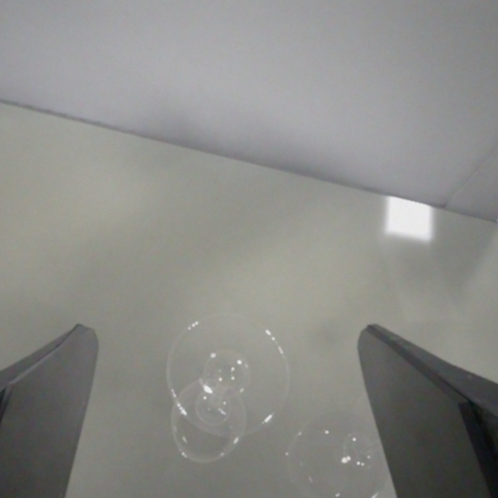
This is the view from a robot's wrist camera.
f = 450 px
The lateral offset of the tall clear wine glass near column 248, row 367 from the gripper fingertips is 0.014 m to the right.
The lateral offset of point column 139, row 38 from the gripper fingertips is 0.075 m to the left.
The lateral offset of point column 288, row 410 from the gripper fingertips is 0.065 m to the right.
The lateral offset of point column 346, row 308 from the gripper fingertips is 0.128 m to the right.
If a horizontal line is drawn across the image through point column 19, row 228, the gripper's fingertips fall below it.
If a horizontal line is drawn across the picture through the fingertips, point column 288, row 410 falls below it.
